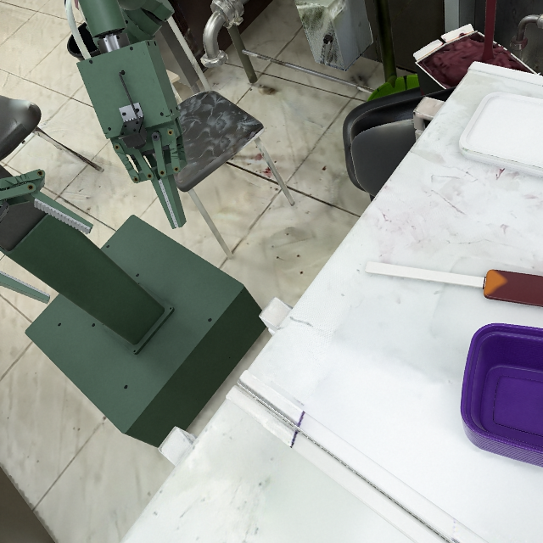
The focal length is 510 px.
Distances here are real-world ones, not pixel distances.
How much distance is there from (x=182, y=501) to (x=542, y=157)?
71.6cm

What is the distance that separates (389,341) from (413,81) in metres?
1.311

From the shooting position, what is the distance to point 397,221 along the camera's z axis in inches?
31.93

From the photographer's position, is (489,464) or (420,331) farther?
(420,331)

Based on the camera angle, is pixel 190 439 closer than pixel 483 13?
Yes

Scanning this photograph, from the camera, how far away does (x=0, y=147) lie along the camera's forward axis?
2025mm

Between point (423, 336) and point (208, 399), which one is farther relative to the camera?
point (208, 399)

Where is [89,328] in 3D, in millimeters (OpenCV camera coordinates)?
(-580, 183, 1636)

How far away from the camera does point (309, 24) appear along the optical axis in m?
1.578

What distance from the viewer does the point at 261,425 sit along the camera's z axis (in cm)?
71.5

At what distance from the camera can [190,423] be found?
1.658 metres

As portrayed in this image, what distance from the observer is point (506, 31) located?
1440 mm

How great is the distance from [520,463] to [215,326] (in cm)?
102.7

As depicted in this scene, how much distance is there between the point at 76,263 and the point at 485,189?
3.033 ft

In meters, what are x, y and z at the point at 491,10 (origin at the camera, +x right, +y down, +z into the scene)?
(0.474, -0.562, 1.106)

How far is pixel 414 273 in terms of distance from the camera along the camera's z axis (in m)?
0.751

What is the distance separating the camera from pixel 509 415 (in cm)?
56.1

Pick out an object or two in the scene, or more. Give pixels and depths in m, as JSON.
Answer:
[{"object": "spatula", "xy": [531, 287], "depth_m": 0.690}, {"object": "lid", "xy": [499, 121], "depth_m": 0.821}, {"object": "black chair", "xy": [27, 119], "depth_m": 2.101}]
